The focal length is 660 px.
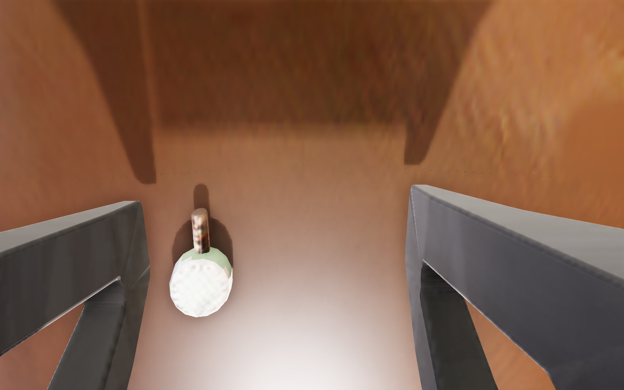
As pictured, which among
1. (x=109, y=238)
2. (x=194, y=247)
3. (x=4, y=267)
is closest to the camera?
(x=4, y=267)

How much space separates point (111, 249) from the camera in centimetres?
9.0

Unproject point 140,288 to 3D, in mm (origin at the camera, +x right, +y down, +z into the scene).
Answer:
(-27, 15, 105)

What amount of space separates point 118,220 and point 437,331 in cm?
4.7

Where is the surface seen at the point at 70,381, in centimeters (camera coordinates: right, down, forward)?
(-3.2, 2.5, 8.9)

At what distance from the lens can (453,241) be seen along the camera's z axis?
0.250ft

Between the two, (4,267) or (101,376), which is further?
(101,376)

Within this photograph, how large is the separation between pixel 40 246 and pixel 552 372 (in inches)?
2.01

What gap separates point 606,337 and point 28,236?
0.187 feet

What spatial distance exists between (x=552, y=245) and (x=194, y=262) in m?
0.078

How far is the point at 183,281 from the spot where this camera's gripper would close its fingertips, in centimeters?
2.2

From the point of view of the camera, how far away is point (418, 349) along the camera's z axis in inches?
3.84

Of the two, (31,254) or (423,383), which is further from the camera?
(423,383)

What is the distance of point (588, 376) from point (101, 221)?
0.063m

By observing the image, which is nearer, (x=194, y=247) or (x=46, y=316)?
(x=46, y=316)

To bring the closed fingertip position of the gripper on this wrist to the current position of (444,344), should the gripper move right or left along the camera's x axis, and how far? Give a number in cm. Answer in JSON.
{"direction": "right", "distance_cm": 2.4}

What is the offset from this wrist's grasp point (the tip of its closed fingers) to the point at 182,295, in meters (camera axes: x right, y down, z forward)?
(-0.018, 0.012, 0.011)

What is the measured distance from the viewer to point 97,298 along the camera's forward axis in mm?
97

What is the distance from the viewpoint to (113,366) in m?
0.092

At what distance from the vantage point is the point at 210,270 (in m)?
0.118

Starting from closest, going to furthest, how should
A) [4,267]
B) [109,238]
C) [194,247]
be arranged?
[4,267]
[109,238]
[194,247]

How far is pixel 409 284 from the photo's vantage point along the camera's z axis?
0.345 feet

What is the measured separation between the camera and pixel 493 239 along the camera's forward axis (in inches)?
2.45

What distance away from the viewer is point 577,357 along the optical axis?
0.148 ft

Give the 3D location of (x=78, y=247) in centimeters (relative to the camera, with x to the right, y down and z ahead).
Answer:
(-2.8, 0.6, 7.9)
